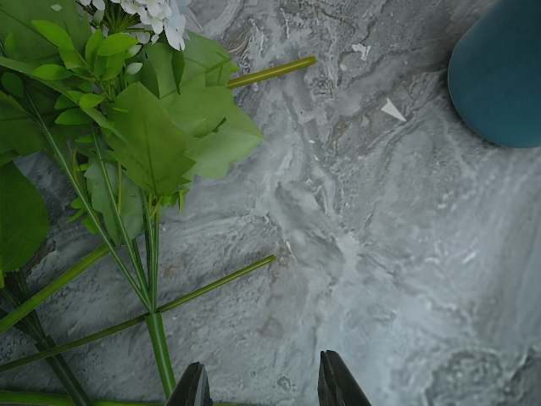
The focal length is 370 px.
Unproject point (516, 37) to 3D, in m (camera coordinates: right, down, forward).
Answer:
(0.127, -0.085, 0.192)

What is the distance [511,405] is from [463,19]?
264 millimetres

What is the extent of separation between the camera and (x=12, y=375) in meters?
0.226

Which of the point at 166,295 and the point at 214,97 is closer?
the point at 214,97

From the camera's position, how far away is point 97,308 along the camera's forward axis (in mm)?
233

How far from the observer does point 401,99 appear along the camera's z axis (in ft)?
0.856

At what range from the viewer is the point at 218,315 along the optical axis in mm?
235

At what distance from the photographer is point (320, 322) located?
0.777ft

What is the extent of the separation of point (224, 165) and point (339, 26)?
13.7 cm

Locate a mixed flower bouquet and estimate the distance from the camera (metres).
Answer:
[177, 118], 0.215 metres

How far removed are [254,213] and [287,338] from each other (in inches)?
3.23

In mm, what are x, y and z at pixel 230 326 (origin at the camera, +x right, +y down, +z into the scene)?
(-25, 78, 234)

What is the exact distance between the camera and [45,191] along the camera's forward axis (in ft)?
0.795

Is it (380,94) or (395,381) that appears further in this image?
(380,94)

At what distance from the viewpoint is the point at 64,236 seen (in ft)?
0.784

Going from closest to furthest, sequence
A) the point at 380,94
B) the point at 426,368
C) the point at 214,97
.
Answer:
the point at 214,97 < the point at 426,368 < the point at 380,94

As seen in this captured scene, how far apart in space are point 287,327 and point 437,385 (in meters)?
0.101

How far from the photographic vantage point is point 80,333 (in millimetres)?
231
